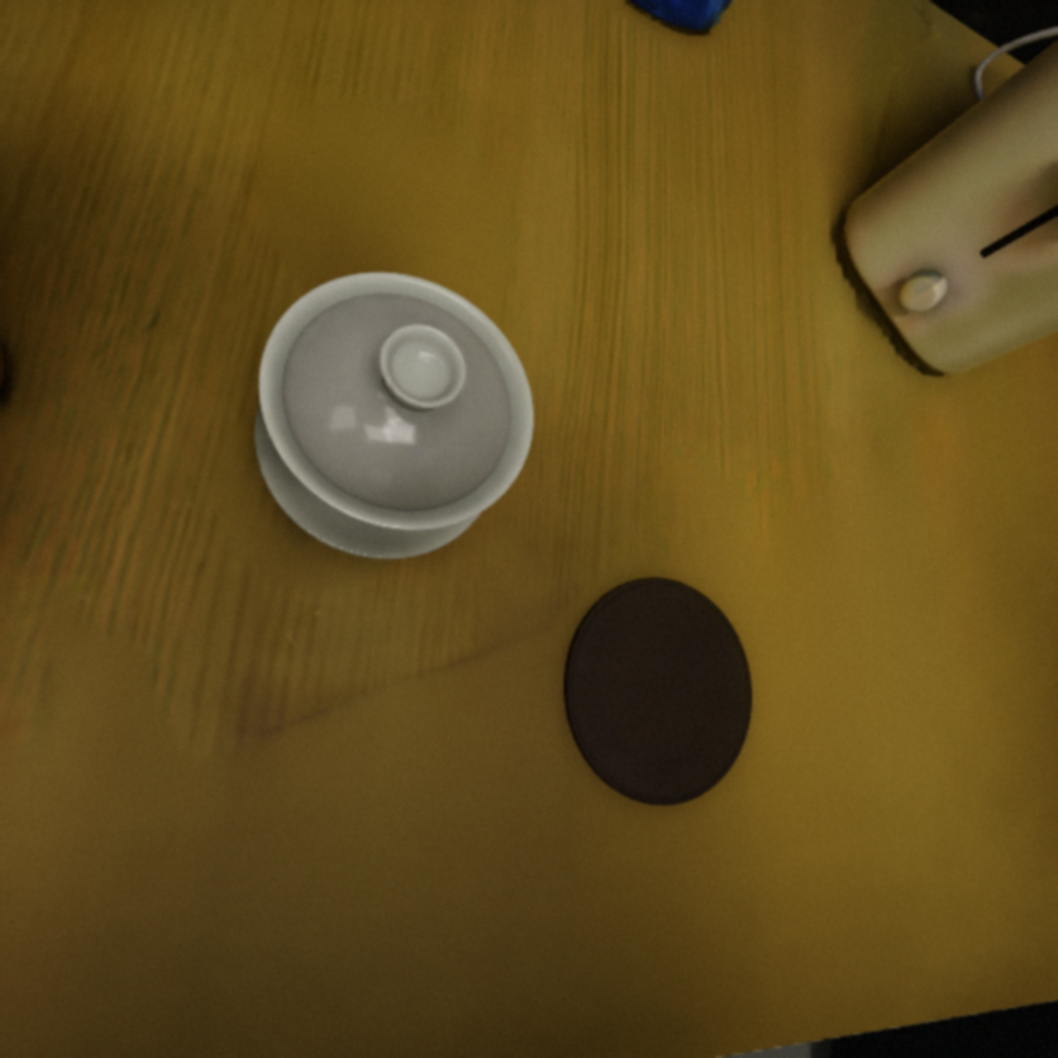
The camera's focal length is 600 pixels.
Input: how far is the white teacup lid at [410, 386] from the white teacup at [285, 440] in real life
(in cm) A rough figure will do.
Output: 4 cm.
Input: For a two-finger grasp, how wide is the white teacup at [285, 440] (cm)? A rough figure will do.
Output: 9 cm.
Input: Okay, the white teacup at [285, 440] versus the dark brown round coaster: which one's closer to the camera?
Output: The white teacup.
